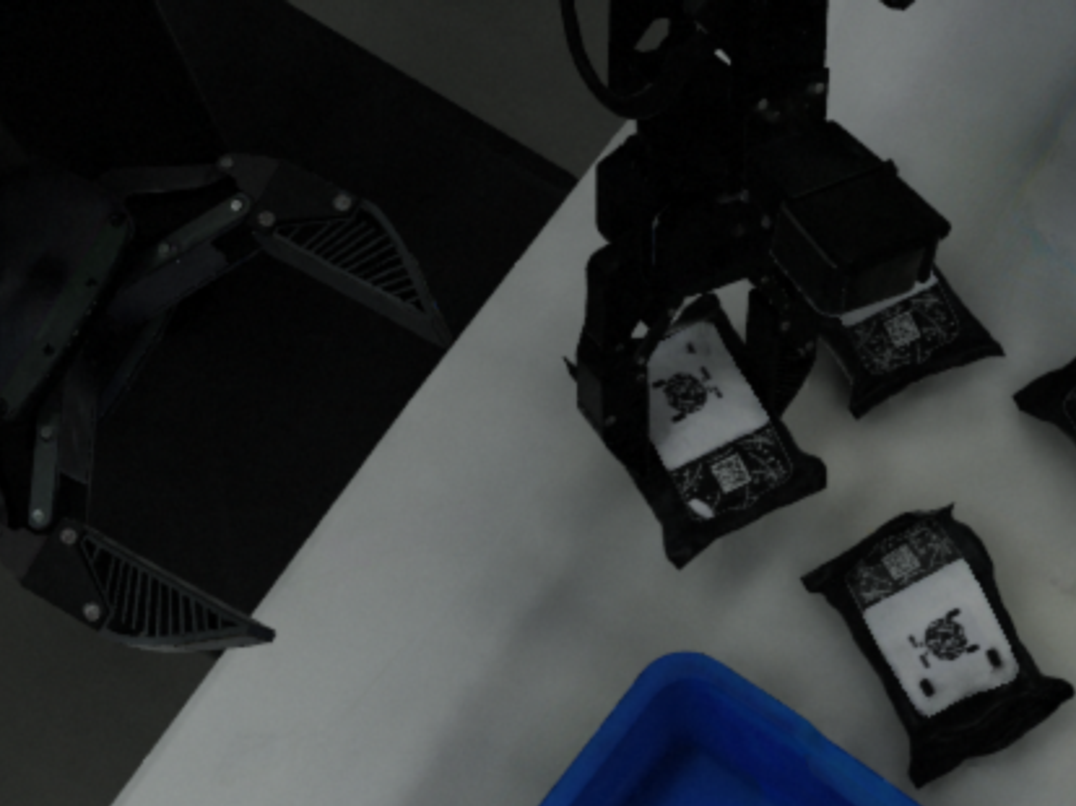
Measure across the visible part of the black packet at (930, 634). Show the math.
Real size ≈ 12.1 cm
Edge pixels: (868, 535), (1003, 750)
Size in the image = sqrt((1003 - 868)^2 + (750 - 535)^2) = 254 px
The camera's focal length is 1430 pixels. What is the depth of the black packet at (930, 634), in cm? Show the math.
Depth = focal length * real size / size in the image = 1430 * 12.1 / 254 = 68.1 cm
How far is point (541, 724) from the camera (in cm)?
72.2
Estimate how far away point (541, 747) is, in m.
0.718
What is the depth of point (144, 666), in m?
1.517
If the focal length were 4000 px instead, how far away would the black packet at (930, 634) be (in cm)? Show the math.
Depth = focal length * real size / size in the image = 4000 * 12.1 / 254 = 190.6 cm
